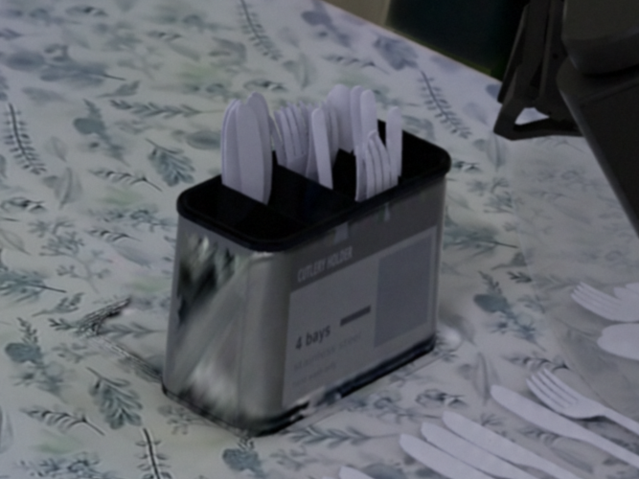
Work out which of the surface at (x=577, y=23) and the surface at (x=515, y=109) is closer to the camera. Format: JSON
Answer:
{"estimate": "surface at (x=577, y=23)"}
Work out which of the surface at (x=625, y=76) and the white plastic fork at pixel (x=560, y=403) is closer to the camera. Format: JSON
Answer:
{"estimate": "surface at (x=625, y=76)"}
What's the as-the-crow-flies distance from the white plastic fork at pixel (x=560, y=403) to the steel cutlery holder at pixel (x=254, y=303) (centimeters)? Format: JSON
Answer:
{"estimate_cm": 22}
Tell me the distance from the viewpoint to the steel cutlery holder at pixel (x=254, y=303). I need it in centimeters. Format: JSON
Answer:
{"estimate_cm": 192}
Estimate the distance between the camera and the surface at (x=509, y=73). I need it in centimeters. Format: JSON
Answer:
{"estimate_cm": 193}
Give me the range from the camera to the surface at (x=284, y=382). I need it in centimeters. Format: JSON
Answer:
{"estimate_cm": 195}
